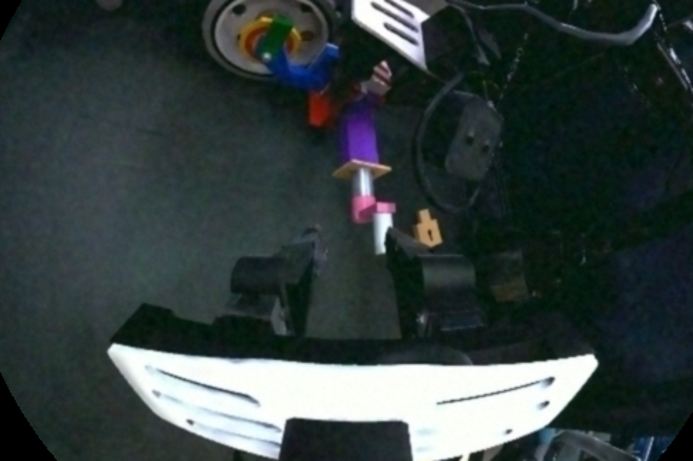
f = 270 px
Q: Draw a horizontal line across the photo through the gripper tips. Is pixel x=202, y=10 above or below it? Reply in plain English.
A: In the photo, pixel x=202, y=10 is above the gripper tips.
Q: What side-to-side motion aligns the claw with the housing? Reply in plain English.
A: Looks like 4 mm right.
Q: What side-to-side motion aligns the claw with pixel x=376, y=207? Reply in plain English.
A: Looks like 15 mm right.
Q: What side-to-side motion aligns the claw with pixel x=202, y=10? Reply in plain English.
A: Looks like 205 mm left.
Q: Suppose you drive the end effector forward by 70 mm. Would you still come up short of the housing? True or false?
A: true
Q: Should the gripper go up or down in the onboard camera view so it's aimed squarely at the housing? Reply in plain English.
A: It's up.
